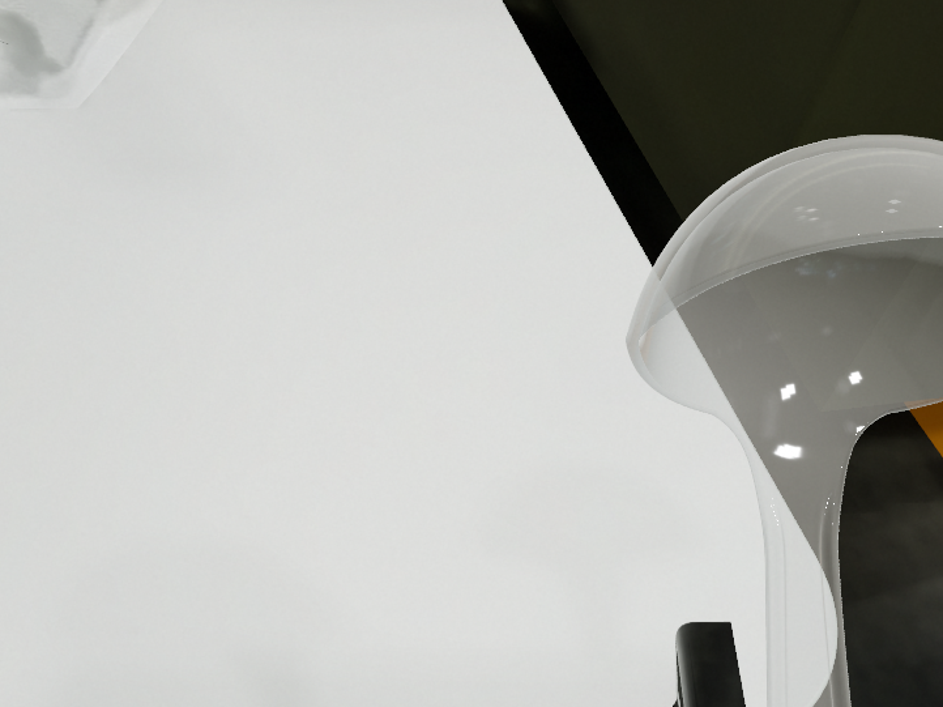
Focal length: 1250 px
Is the clear spoon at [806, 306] less than 0.02 m from where the fingers end? Return a boolean.

false

How far is point [207, 582] from the end effector fingertips in m? Roughly is fine.

0.19

